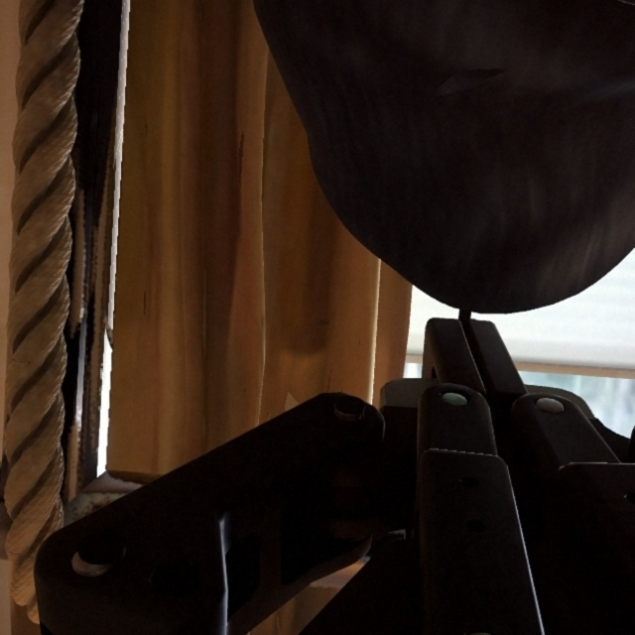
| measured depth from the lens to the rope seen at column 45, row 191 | 6 inches. |
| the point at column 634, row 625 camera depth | 3 inches. |
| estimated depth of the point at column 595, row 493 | 4 inches. |
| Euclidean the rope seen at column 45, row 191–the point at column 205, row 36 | 35 inches. |
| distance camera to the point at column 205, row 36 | 37 inches. |
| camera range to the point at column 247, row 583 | 4 inches. |
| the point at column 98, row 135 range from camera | 6 inches. |
